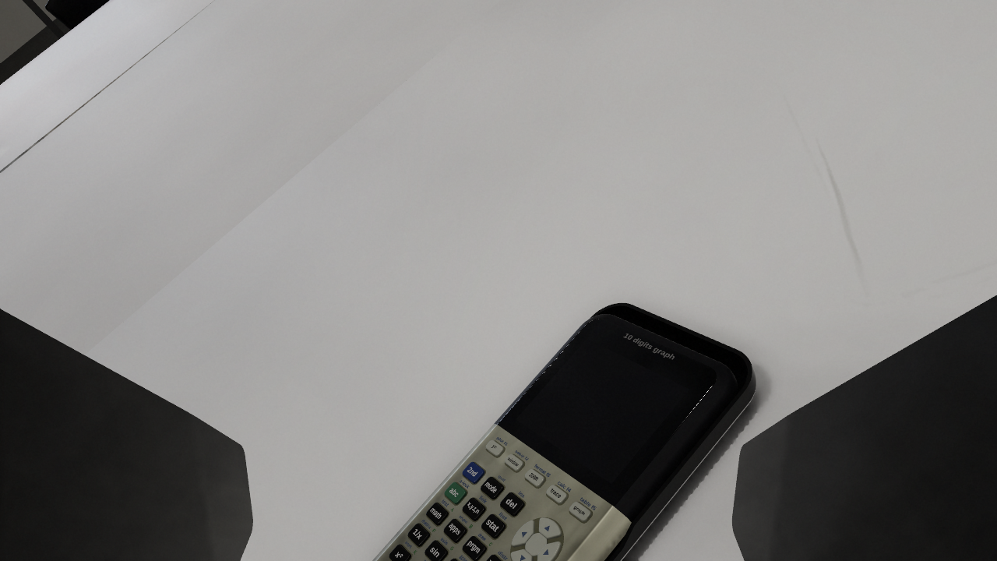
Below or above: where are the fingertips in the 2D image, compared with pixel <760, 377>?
below

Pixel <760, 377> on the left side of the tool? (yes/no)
no

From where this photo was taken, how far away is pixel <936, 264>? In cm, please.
32.5 cm

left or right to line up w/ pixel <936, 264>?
right

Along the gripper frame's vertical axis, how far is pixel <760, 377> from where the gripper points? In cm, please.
9.6 cm down

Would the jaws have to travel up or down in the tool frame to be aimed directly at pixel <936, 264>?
down

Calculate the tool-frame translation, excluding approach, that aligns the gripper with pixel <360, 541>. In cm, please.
5.9 cm left and 18.7 cm down

